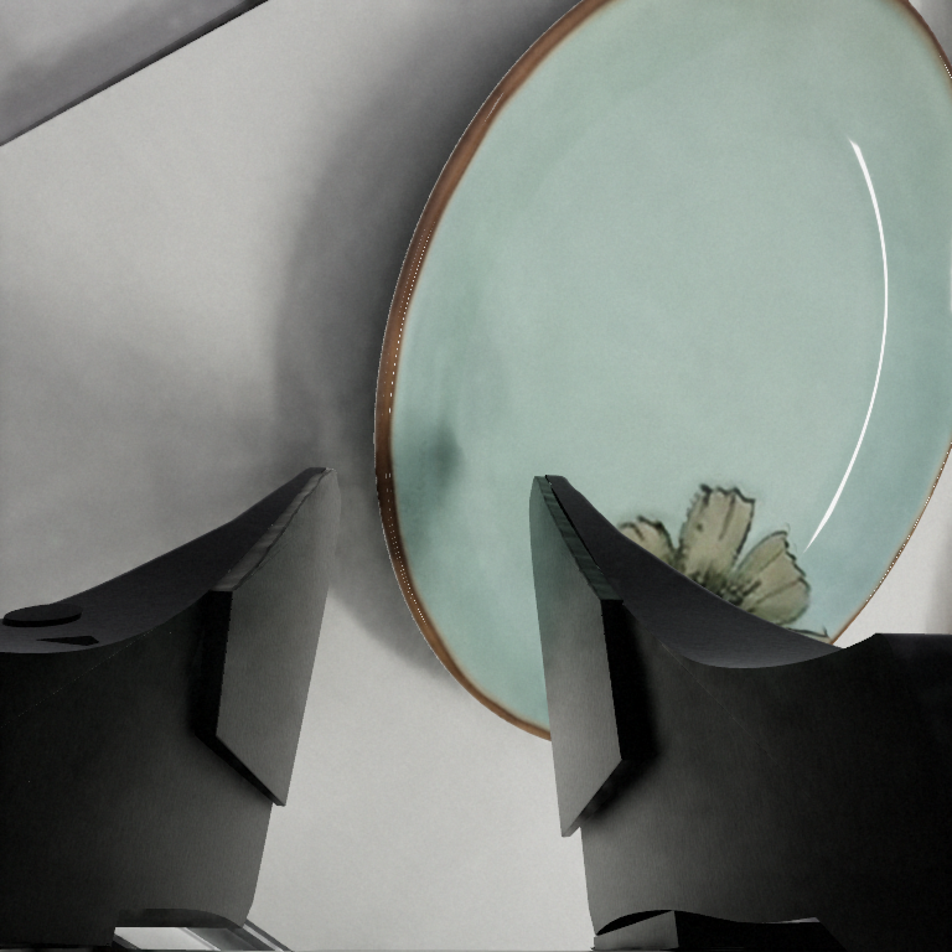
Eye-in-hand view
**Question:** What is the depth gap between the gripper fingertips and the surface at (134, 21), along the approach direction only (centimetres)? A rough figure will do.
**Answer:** 6 cm

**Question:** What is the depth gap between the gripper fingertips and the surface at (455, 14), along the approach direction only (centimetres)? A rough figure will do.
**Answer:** 8 cm

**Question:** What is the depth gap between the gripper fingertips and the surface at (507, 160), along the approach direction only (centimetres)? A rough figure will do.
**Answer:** 5 cm

